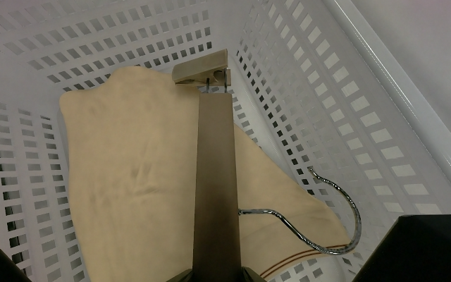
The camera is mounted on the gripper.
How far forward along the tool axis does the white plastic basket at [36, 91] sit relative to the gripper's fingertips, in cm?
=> About 8 cm.
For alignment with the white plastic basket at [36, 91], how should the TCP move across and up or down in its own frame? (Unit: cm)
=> 17 cm left / 11 cm up.
